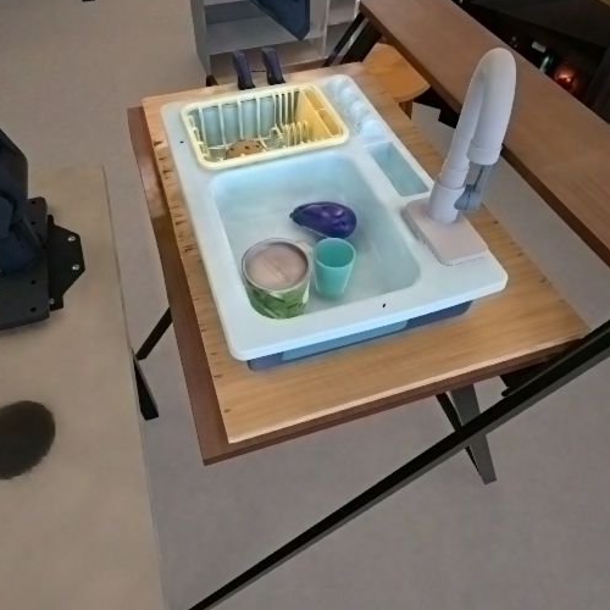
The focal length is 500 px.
Question: Measure the straight-line distance from the teal cup near column 334, row 269 to the faucet spout near column 484, row 106.
Answer: 19.0 cm

Question: Measure the straight-line distance from the purple eggplant near column 339, row 215 to the yellow dish rack near column 310, row 120.
Answer: 16.3 cm

Question: Measure the straight-line distance from the point at column 488, row 256 to the point at column 239, row 353.
Answer: 25.1 cm

Question: Measure the straight-line distance from the point at column 78, row 427 to the point at column 244, row 304.
Answer: 20.1 cm

Question: Measure the straight-line distance from the point at column 211, row 238 to the point at column 218, row 172.
Answer: 10.1 cm

Question: Let me know the depth of the faucet spout near column 484, row 106.
Answer: 33.2 cm

